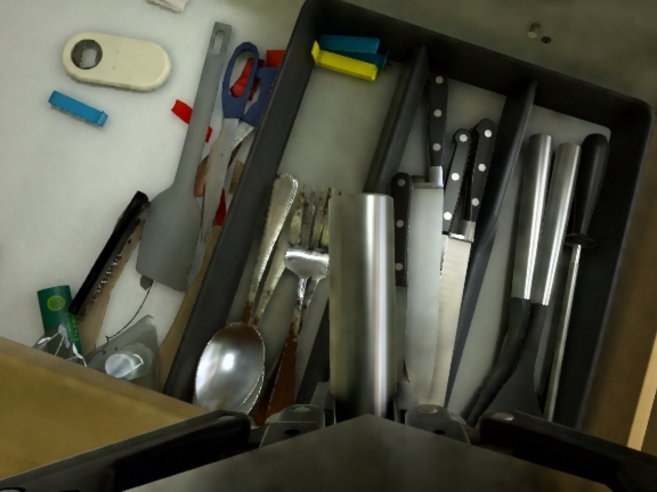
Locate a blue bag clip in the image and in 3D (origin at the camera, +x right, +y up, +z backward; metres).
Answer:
[331, 43], at (0.003, 0.194, -0.447)

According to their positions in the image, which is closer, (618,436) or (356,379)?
(356,379)

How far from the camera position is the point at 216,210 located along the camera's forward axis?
1.490ft

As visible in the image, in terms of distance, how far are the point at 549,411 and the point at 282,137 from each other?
34.6 cm

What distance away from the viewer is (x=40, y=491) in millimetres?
80

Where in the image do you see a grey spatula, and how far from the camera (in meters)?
[176,204], 0.455 meters

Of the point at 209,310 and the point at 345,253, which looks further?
the point at 209,310

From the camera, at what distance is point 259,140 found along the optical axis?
0.409 meters

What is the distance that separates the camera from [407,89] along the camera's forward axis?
421mm

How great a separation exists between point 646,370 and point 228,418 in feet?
1.135

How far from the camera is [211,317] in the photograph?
417 millimetres

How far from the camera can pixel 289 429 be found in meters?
0.093

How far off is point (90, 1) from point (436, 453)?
1.909ft

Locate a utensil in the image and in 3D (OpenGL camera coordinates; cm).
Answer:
[541, 142], at (19.9, 9.6, -42.1)

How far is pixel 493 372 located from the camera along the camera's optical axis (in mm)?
408

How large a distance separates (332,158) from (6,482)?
1.282 ft

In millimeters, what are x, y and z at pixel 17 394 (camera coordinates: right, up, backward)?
(-163, -78, -258)

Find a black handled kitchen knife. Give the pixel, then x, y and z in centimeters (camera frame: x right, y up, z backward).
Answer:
(486, 140), at (14.9, 9.9, -42.7)

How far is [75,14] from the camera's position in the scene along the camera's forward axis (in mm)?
489

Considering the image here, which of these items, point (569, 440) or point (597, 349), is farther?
point (597, 349)

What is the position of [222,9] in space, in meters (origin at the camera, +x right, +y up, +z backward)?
(-0.106, 0.240, -0.482)
